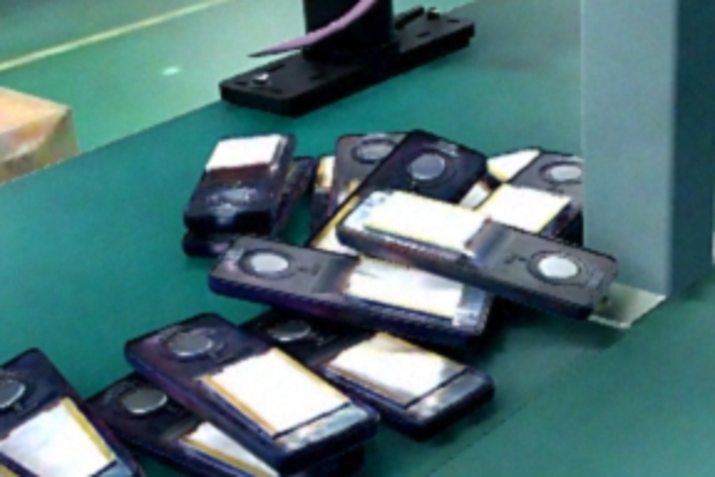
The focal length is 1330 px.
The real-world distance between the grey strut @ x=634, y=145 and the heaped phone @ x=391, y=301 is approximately 12.3 centimeters.
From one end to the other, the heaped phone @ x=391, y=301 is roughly 11.9 centimeters.
